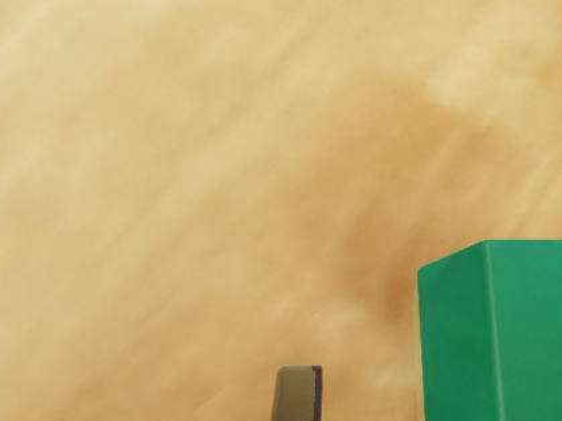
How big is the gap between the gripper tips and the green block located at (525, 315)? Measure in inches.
approximately 0.6 in
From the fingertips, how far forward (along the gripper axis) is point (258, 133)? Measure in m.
approximately 0.082 m
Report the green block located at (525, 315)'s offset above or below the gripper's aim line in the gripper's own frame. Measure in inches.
up: 0.5 in
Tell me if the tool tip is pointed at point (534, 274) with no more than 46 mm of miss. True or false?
true
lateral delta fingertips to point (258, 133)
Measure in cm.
left: 4.6 cm
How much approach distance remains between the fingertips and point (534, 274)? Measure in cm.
approximately 1.5 cm
